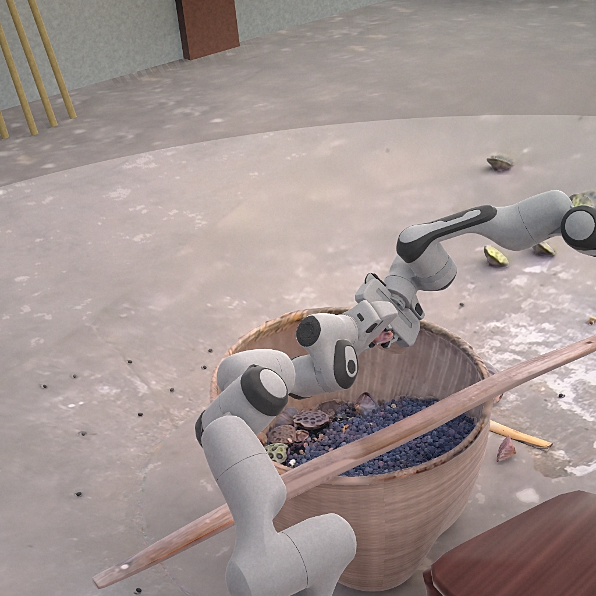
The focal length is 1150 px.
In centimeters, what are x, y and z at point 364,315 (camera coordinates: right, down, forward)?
(15.4, 4.1, 265.5)

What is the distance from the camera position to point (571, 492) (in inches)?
97.60

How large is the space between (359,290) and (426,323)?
10.76 inches

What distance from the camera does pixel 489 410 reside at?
8.799ft

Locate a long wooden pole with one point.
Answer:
(349, 451)

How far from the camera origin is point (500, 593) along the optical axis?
7.321ft

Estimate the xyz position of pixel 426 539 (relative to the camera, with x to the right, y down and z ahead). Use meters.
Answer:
(0.297, 0.559, 2.659)

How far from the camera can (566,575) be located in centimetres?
225.8

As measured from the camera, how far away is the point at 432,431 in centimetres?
288.7

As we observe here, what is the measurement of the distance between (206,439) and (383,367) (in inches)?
41.13

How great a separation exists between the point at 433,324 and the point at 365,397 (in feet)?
0.957

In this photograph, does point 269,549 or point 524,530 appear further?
point 524,530

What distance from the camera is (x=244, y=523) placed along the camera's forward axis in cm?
207.7

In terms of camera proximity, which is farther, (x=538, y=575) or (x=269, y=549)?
(x=538, y=575)

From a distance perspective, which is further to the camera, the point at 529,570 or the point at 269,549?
the point at 529,570

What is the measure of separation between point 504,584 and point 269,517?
51.7 cm

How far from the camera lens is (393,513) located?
2540 millimetres

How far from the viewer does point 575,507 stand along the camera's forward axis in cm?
243.5
